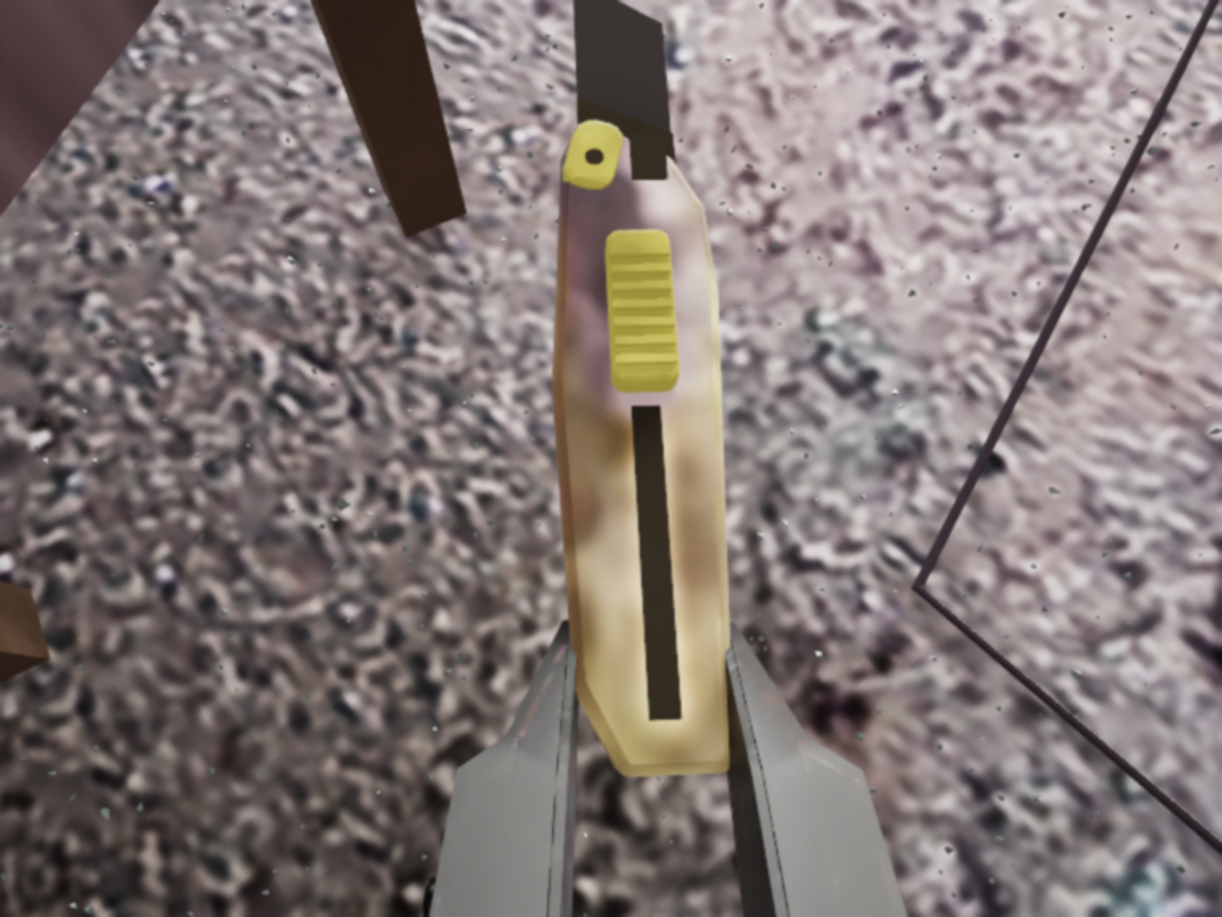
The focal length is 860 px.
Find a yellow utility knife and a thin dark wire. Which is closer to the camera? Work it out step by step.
Yellow utility knife: pixel (670, 538), depth: about 12.2 cm
Thin dark wire: pixel (1047, 325), depth: about 35.5 cm
Depths: 12.2 < 35.5
Closer: yellow utility knife
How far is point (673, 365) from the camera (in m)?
0.13
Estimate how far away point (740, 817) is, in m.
0.10
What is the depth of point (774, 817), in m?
0.09
